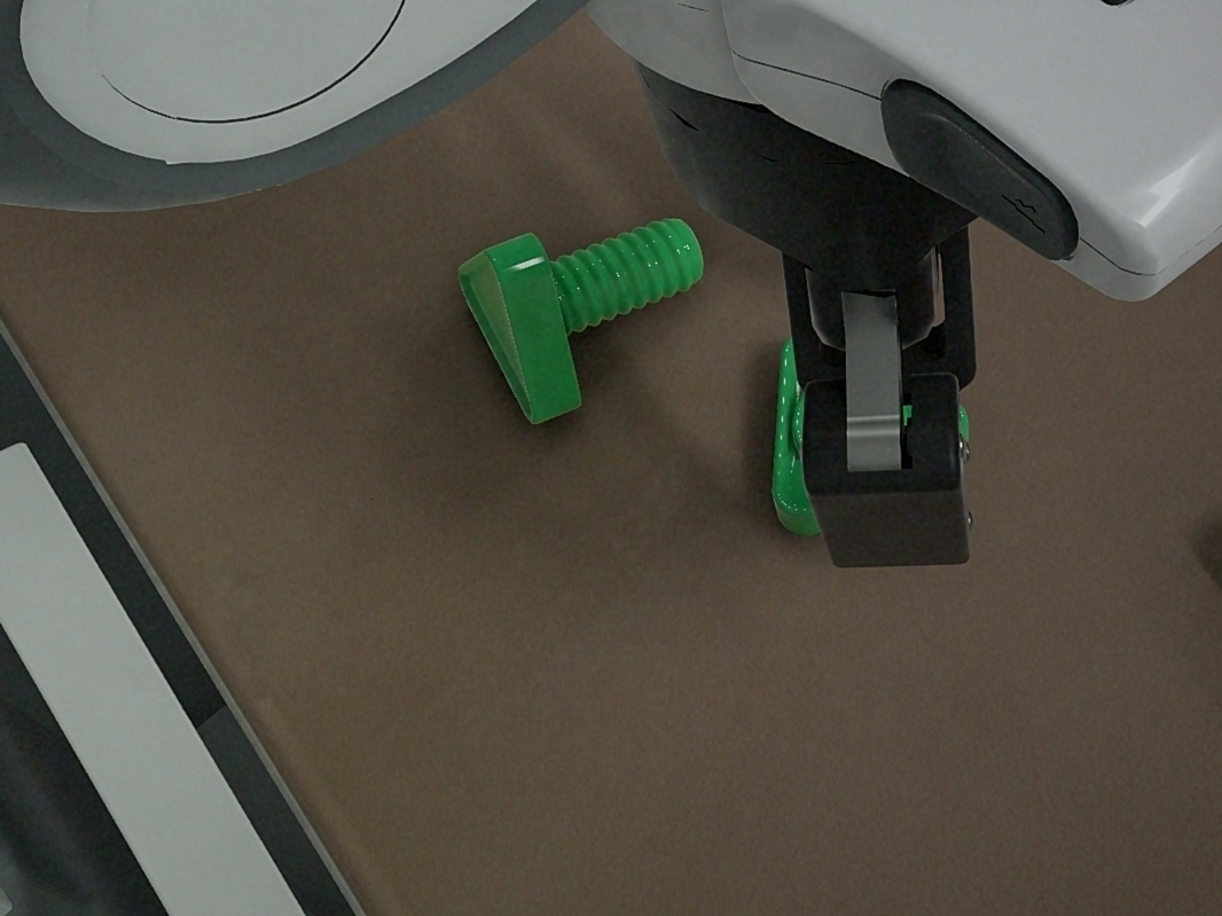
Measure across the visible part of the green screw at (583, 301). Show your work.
Real span ≈ 6.1 cm
Endpoints: (491, 348), (699, 244)
Apparent span = √((699 - 491)² + (348 - 244)²) = 233 px
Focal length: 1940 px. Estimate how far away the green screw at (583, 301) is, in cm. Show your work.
Distance from the camera = focal length · real span / apparent span = 1940 · 6.1 / 233 = 50.8 cm
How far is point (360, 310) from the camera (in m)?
0.535
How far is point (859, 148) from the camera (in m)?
0.276
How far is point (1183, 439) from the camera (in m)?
0.470
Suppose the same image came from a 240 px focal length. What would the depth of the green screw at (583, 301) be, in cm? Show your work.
Distance from the camera = focal length · real span / apparent span = 240 · 6.1 / 233 = 6.3 cm
